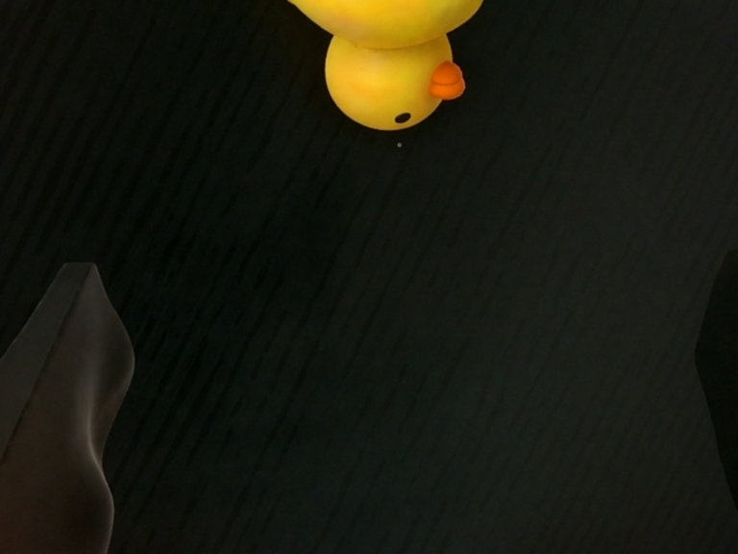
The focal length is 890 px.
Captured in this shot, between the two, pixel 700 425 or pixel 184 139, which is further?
pixel 700 425

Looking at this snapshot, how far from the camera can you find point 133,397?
0.711ft

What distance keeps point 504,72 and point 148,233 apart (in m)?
0.10

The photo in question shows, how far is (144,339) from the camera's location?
0.706 ft

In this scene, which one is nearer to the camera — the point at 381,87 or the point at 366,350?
the point at 381,87

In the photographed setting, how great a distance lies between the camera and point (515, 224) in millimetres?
226

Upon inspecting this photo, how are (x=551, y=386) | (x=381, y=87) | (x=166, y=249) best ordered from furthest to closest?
1. (x=551, y=386)
2. (x=166, y=249)
3. (x=381, y=87)

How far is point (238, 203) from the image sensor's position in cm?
21.4

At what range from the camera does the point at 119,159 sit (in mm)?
209

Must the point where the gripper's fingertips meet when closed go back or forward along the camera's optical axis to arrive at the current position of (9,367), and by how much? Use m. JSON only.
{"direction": "back", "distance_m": 0.025}

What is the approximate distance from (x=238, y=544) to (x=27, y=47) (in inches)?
5.12

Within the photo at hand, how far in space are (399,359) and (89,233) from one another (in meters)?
0.08

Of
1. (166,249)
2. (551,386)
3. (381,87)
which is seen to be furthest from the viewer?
(551,386)

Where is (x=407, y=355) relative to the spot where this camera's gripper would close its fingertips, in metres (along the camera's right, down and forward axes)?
(0.005, 0.015, 0.112)

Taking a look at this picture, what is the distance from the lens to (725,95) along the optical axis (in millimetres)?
230

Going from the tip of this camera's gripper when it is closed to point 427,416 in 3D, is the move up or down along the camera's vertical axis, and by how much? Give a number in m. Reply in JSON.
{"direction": "down", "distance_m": 0.031}

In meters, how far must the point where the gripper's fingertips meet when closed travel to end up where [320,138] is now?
0.11

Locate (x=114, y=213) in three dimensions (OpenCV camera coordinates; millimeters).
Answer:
(-60, -15, 210)

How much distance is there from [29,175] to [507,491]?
143 millimetres

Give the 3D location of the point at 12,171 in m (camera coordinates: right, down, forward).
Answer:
(-0.082, -0.024, 0.205)

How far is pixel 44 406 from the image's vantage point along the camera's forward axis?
0.09 m

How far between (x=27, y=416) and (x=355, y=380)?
14.3 centimetres

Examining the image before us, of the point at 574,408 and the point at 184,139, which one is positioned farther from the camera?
the point at 574,408

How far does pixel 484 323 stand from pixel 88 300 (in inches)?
5.50

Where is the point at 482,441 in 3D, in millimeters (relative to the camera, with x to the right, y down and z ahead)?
(30, 43, 232)

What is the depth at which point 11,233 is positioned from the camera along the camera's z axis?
0.21 metres

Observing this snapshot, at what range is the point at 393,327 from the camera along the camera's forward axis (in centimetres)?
22.4
